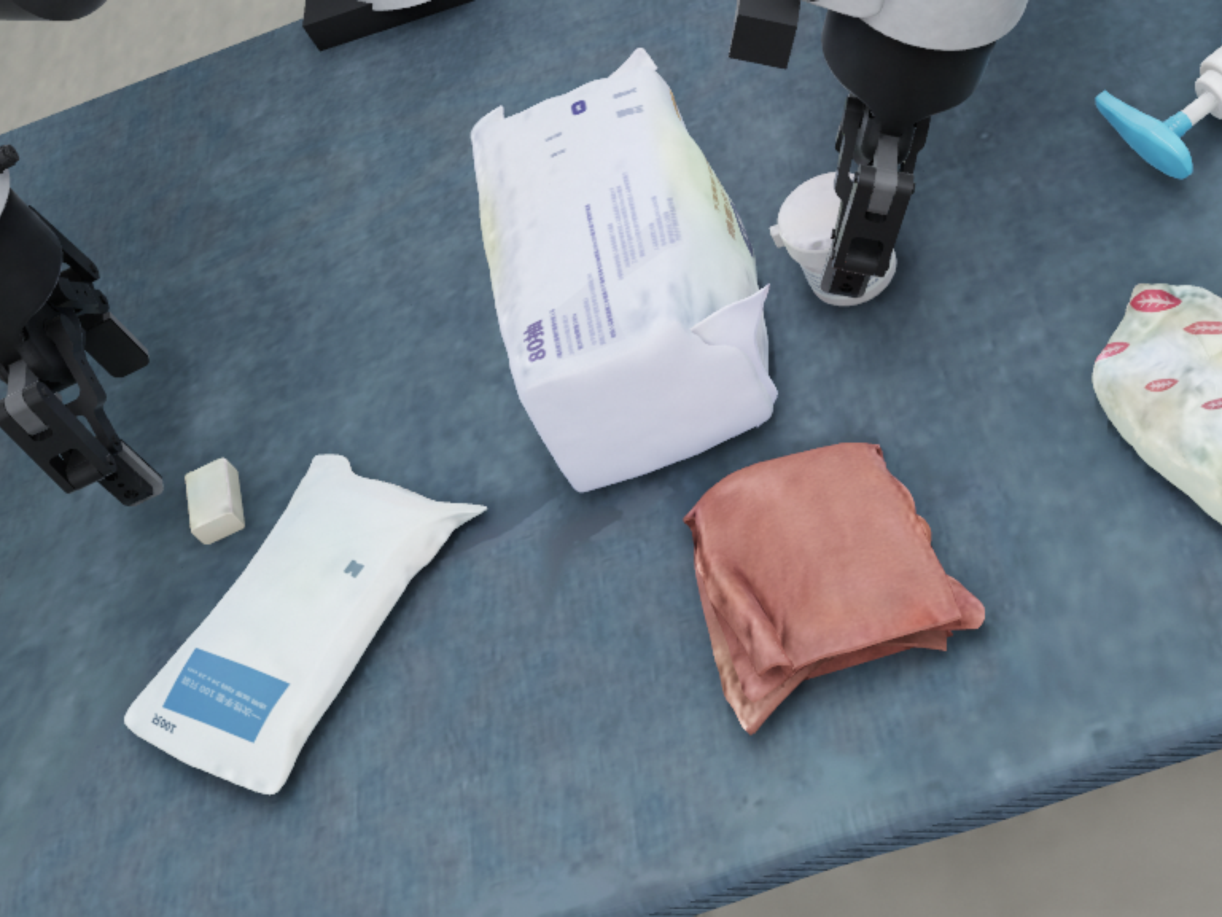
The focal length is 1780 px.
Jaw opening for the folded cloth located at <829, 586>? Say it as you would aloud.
One hundred twelve millimetres.
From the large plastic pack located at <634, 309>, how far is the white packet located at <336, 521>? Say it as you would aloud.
Two hundred four millimetres.
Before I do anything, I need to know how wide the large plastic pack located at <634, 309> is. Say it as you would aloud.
One hundred thirty-four millimetres.
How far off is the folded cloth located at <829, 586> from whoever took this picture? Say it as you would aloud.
Seven hundred eighty-three millimetres.
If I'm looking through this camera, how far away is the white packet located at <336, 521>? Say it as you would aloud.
Nine hundred three millimetres.
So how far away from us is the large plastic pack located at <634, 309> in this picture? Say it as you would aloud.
Eight hundred twenty-two millimetres.
